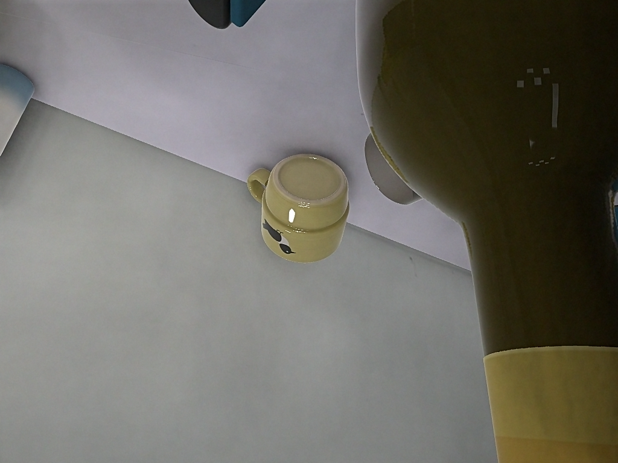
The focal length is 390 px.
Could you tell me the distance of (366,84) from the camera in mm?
108

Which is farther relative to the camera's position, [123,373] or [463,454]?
[463,454]

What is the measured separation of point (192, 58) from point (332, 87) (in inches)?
4.10

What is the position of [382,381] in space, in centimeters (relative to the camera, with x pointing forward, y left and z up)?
(44.3, -8.4, -17.2)

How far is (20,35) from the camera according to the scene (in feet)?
0.90

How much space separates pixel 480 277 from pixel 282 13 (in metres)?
0.23

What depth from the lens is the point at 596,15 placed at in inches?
2.84

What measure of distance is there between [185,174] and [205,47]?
0.494ft

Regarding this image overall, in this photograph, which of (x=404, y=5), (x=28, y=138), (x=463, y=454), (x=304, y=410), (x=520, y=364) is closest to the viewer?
(x=520, y=364)

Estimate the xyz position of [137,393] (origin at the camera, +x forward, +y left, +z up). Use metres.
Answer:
(0.305, 0.135, -0.128)

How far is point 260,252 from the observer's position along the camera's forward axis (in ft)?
1.35

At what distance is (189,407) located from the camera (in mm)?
322

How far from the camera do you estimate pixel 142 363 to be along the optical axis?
0.31m

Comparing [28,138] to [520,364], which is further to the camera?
[28,138]

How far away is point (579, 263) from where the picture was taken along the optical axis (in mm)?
71

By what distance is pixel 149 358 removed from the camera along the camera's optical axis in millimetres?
318

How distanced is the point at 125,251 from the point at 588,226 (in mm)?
338
